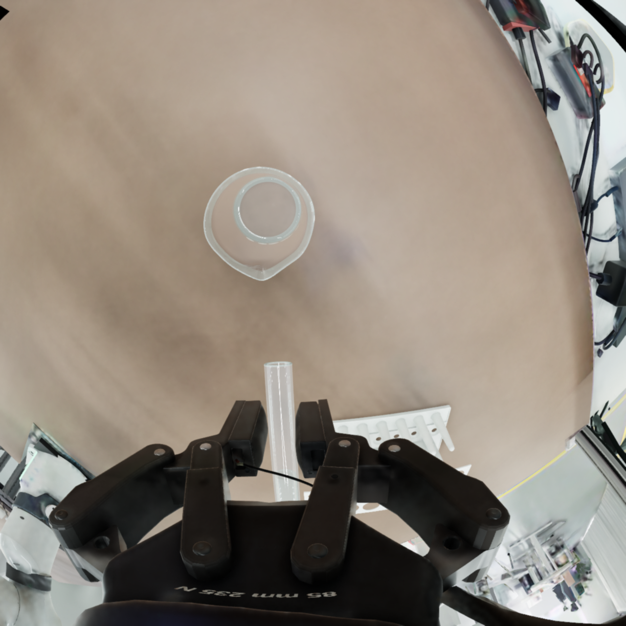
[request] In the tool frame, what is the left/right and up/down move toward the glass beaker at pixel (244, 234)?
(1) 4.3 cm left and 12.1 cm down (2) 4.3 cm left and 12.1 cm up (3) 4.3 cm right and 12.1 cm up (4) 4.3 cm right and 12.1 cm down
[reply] (2) 4.3 cm left and 12.1 cm up
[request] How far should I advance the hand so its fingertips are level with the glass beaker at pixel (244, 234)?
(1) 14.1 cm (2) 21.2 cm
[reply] (1) 14.1 cm
